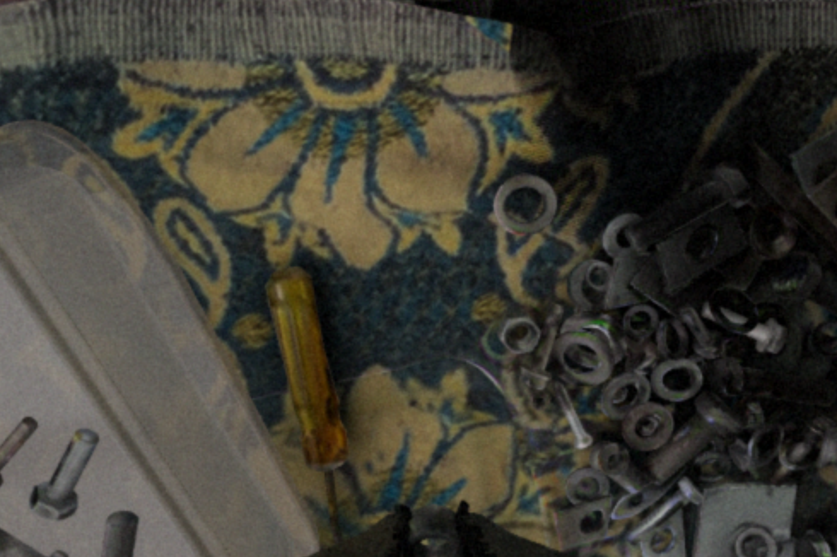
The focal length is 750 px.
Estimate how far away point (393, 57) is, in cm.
27.2
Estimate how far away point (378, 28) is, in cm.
27.1
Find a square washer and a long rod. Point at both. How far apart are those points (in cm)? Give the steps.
Square washer: at (668, 257), depth ≈ 28.5 cm
Long rod: at (808, 212), depth ≈ 28.2 cm
Gap across the image ≈ 5.5 cm
Depth gap = 28.5 − 28.2 = 0.3 cm
Total distance = √(gap across the image² + depth gap²) = √(5.5² + 0.3²) = 5.5 cm
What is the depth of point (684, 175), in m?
0.288
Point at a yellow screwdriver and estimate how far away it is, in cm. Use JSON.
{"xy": [311, 357], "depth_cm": 28.2}
